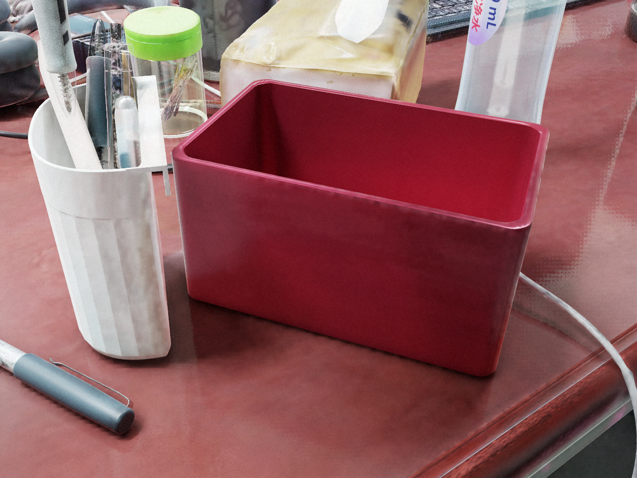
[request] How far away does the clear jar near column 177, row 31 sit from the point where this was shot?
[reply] approximately 0.423 m
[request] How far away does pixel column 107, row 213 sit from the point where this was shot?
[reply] approximately 0.244 m
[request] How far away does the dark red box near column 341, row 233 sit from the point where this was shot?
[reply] approximately 0.273 m
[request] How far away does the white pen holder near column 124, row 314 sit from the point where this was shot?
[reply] approximately 0.274 m
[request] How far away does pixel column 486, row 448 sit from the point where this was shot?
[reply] approximately 0.262 m
